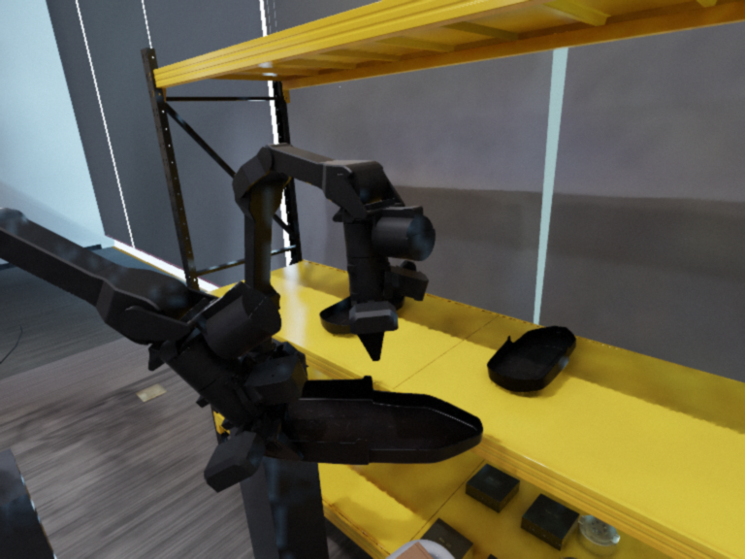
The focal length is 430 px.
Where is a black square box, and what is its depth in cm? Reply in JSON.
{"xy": [494, 492], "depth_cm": 128.4}
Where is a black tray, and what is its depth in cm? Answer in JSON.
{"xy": [537, 355], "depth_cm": 105.8}
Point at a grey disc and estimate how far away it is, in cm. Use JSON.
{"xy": [595, 530], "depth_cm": 115.0}
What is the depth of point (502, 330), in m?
1.204
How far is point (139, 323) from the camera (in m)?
0.442
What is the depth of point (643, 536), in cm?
64.7
